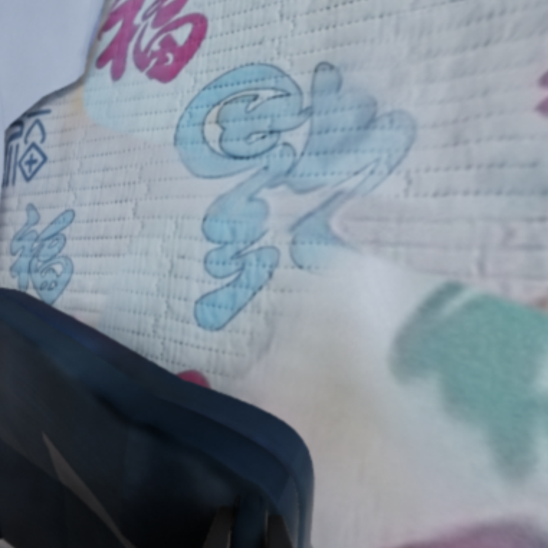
**Question:** Distance between pixel (51, 91) and pixel (169, 488) please
I need it in meters. Number only.
**Answer:** 0.295

**Question:** Find the distance between pixel (189, 59) and the camera. I need it in meters. Number only.
**Answer:** 0.228

**Question:** Depth reading at pixel (169, 488) (meters)? Number only.
**Answer:** 0.102

**Question:** does pixel (112, 465) sit further than 0.2m away from the lens
**Answer:** no

